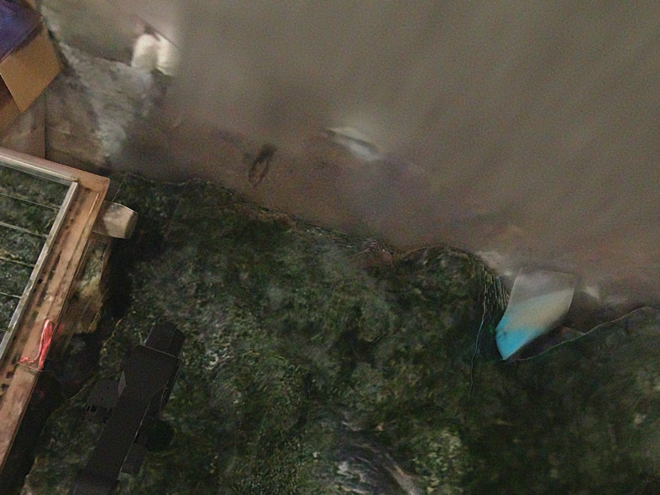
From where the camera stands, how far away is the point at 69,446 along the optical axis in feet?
3.421

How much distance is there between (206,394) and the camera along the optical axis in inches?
47.93

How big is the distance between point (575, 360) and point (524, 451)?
12.09 inches

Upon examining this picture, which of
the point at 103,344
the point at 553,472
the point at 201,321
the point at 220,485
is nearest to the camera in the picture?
the point at 220,485

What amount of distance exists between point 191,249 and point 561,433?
3.426ft

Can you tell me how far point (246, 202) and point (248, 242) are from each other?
0.169m

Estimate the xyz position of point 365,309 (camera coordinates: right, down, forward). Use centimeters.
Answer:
(8.6, 14.9, 137.3)

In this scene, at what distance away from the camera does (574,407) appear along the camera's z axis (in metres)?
1.516

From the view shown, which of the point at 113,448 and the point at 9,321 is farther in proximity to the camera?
the point at 9,321

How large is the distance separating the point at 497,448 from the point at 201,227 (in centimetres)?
89.0

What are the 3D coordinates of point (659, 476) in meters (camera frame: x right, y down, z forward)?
(0.860, 0.599, 1.495)

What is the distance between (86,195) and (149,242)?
8.53 inches

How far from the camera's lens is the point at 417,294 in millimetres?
1439

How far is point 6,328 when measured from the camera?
100.3cm

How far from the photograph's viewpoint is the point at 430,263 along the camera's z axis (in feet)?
4.934

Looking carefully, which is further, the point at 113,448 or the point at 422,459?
the point at 422,459

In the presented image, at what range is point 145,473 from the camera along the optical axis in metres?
1.047

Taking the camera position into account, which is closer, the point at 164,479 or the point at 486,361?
the point at 164,479

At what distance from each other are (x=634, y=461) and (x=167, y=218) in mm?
1333

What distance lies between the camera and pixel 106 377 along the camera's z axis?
115.9cm

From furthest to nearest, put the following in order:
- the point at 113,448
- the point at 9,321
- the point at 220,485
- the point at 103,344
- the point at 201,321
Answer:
the point at 201,321, the point at 103,344, the point at 220,485, the point at 9,321, the point at 113,448

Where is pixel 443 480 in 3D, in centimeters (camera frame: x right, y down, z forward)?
(25.6, 52.7, 129.3)

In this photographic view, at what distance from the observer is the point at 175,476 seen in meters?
1.082
